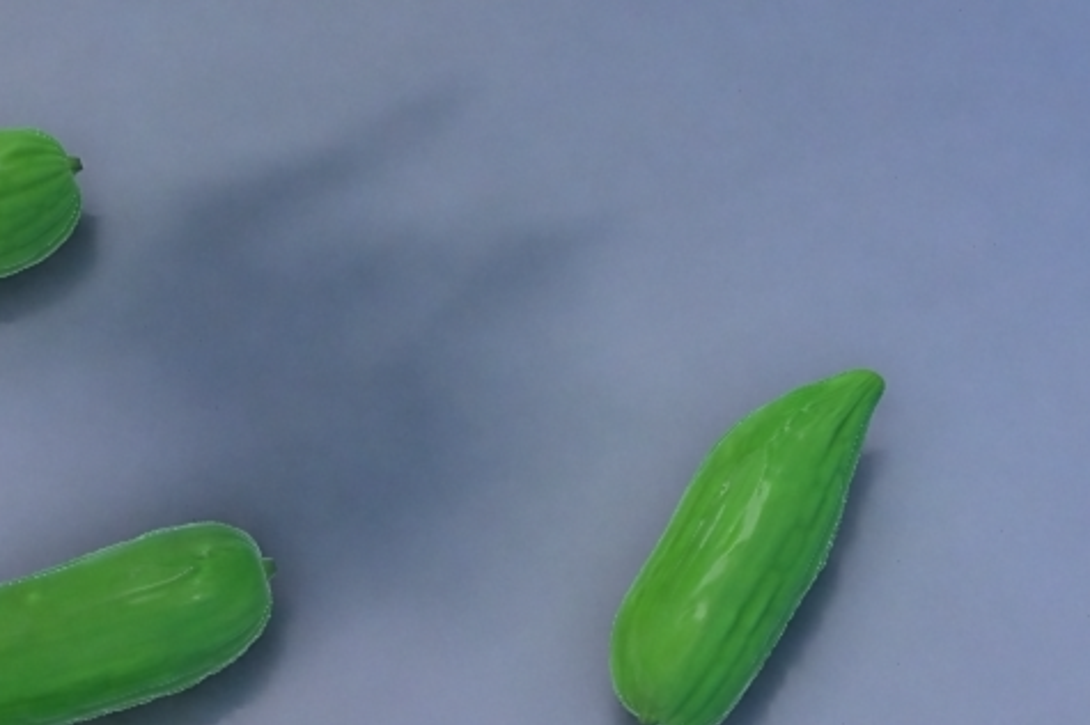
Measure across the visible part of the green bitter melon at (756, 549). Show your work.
Physical span ≈ 4.7 cm
Edge pixels: (678, 504), (811, 581)
Span in pixels = √((811 - 678)² + (581 - 504)²) = 154 px
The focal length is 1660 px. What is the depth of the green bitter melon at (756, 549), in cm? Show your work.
Depth = focal length × physical span / span in pixels = 1660 × 4.7 / 154 = 50.7 cm
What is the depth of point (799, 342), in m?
0.572
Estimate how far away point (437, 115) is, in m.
0.604
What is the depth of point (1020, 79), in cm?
61.2
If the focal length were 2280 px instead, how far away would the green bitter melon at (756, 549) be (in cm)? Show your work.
Depth = focal length × physical span / span in pixels = 2280 × 4.7 / 154 = 69.6 cm
